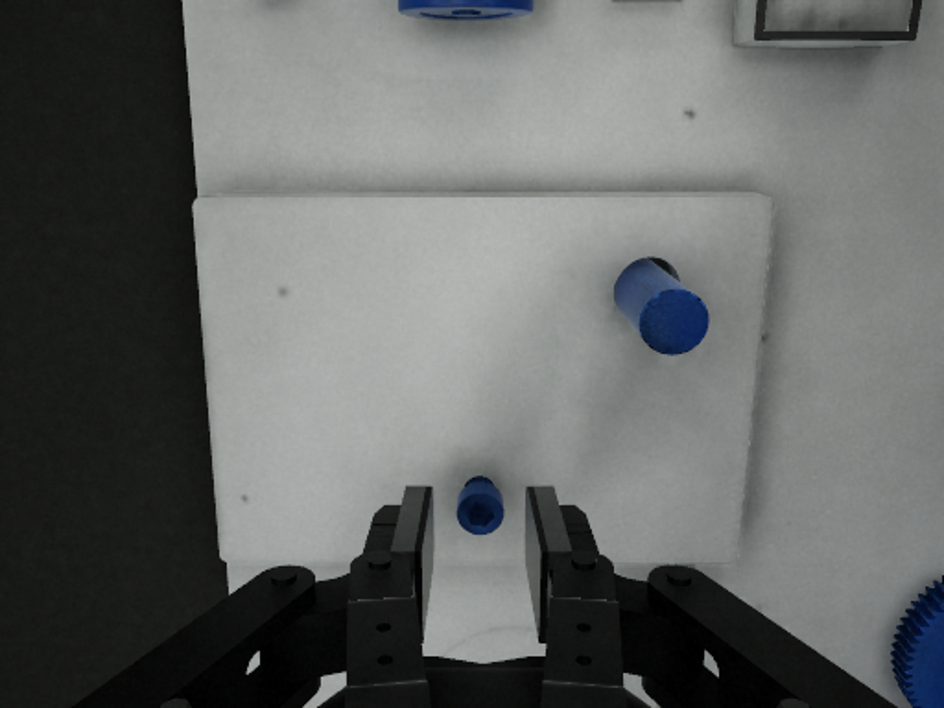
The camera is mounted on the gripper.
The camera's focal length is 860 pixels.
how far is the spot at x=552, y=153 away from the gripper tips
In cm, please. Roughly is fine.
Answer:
10cm
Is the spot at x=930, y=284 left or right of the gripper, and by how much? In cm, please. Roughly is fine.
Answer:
right 13cm
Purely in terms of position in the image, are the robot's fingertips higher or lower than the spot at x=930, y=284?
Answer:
lower
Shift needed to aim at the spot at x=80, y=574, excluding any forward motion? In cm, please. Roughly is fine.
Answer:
left 13cm / down 4cm
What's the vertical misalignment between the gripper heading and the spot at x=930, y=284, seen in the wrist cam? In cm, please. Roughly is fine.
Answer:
up 5cm
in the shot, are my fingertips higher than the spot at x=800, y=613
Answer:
yes
